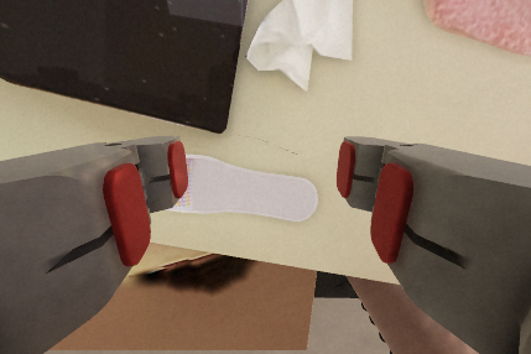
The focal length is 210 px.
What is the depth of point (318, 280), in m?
0.916
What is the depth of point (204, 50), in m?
0.215
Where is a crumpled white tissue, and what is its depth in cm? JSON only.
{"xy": [315, 20], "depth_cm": 21.7}
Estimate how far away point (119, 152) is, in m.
0.069
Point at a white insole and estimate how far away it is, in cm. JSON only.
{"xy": [230, 193], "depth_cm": 28.6}
